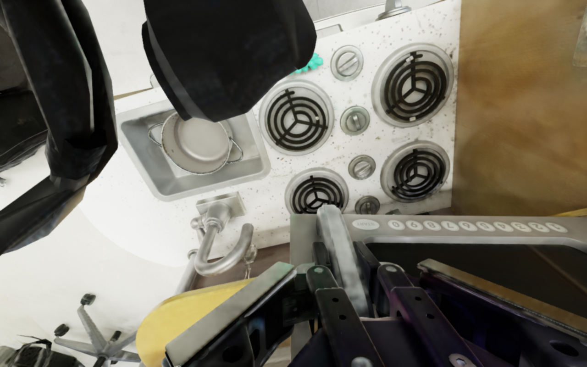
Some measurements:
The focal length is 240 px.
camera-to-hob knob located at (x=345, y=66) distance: 382 millimeters
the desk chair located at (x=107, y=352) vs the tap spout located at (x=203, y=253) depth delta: 1061 millimeters
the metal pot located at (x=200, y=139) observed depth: 519 millimeters
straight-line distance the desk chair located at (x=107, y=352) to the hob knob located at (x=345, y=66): 1987 millimeters
